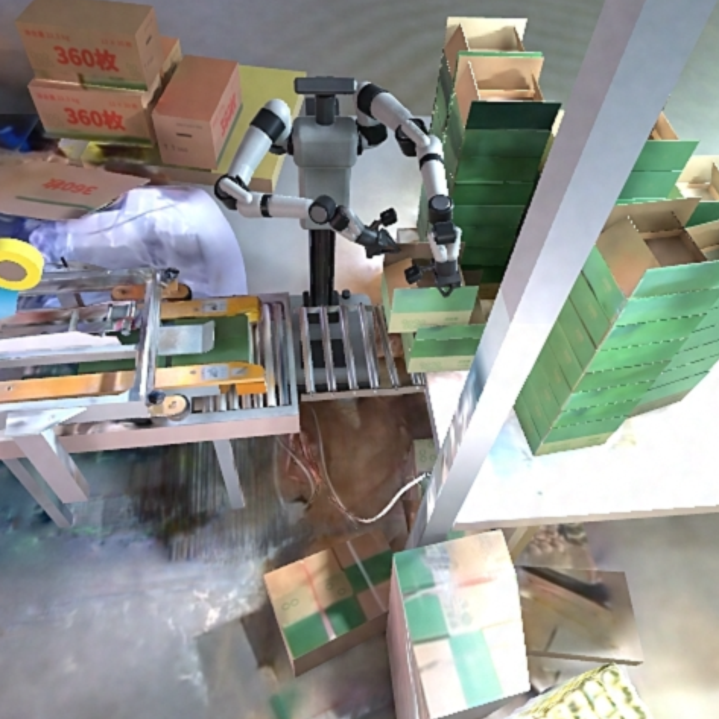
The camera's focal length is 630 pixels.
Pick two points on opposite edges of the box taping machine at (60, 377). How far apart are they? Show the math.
Real size ≈ 83.2 cm
Edge pixels: (34, 498), (85, 263)
Size in the image = √((85 − 34)² + (498 − 263)²) = 240 px
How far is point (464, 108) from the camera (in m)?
1.698
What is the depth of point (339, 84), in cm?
181.4
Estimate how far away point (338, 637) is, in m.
1.995
